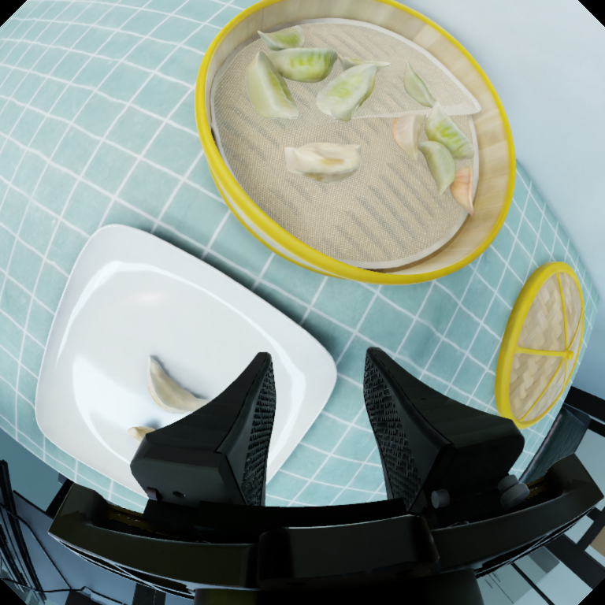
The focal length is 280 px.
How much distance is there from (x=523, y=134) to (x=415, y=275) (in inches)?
10.06

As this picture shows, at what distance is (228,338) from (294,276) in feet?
0.235

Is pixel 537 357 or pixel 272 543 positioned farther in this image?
pixel 537 357

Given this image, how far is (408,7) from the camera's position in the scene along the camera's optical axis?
0.444ft

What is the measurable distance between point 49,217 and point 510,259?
0.486 m

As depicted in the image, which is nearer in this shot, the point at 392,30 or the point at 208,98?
the point at 208,98

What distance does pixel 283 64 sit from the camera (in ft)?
0.526

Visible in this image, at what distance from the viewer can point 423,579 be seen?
0.075ft

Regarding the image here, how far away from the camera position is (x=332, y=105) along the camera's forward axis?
16.3cm

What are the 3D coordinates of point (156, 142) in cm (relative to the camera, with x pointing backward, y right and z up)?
(-18.7, -12.2, 13.3)

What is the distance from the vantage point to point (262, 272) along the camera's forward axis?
21.9 cm

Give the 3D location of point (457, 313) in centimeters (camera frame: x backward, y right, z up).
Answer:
(-26.2, 16.1, -1.2)

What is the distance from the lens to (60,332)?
17.7 cm

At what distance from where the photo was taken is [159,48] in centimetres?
16.6

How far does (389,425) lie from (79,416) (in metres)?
0.275

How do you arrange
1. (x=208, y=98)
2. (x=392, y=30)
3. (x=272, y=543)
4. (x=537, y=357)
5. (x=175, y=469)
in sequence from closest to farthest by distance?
(x=272, y=543)
(x=175, y=469)
(x=208, y=98)
(x=392, y=30)
(x=537, y=357)

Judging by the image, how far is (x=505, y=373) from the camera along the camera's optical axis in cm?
27.5
